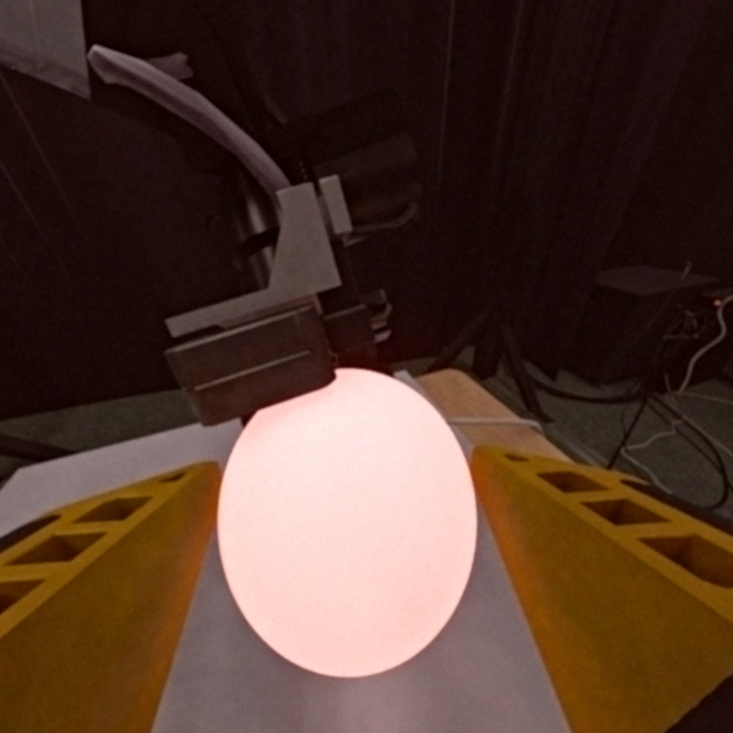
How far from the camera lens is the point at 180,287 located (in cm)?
115.8

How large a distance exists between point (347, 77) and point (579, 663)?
51.62 inches

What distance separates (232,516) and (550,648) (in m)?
0.080

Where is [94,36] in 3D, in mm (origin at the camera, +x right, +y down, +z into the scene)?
(-113, -137, 96)

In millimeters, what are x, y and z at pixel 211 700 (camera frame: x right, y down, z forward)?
(-93, 193, 168)

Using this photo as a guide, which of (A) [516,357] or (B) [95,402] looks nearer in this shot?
(A) [516,357]

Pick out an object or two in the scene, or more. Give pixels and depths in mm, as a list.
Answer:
- table lamp (308, 551): 56 mm

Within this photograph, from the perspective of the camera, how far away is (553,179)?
3.757ft

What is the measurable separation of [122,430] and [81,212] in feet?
3.002

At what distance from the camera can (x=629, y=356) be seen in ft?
4.157

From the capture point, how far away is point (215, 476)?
3.43 inches

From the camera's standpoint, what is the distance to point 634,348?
1.242 meters

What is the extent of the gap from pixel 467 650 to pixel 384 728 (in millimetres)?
61

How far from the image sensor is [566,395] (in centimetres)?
127.5

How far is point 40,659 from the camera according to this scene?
0.127ft

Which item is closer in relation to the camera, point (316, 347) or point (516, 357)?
point (316, 347)

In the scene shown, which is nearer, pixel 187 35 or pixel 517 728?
pixel 187 35

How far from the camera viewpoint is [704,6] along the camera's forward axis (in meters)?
0.699
